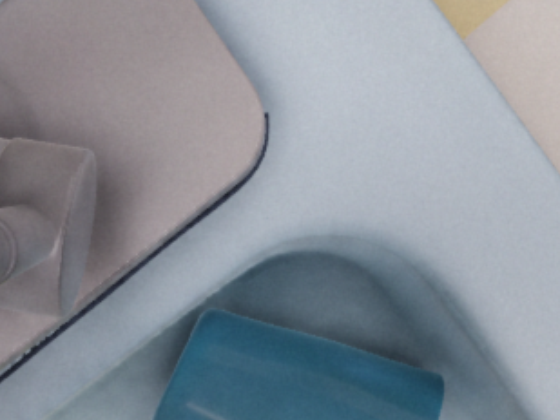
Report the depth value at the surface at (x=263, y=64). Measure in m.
About 0.170 meters

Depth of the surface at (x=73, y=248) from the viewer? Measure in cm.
About 13.6 centimeters

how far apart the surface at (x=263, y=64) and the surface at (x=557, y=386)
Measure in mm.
About 70 millimeters

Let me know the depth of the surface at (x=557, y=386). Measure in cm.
About 17.1 centimeters

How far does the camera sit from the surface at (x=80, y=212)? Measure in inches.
About 5.4 inches

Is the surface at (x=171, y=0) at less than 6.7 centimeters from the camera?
No

